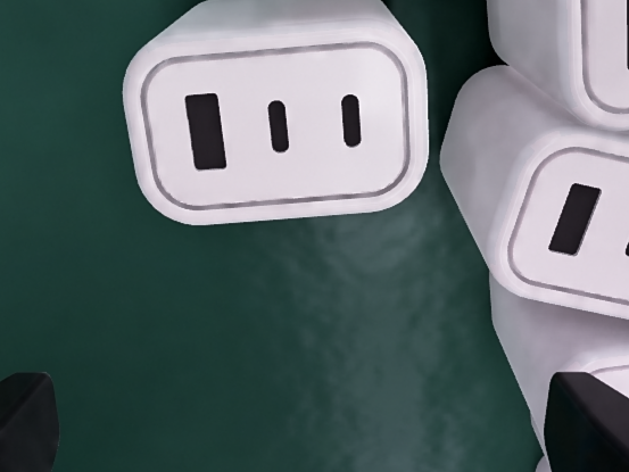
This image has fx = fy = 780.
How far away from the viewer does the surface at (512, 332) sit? around 15.8 centimetres
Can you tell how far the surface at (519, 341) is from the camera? around 15.2 centimetres
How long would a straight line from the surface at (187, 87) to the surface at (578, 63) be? around 5.6 centimetres
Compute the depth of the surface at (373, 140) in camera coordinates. around 11.4 centimetres
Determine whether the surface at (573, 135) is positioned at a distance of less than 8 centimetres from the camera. no
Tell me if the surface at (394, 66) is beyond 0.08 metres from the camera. yes
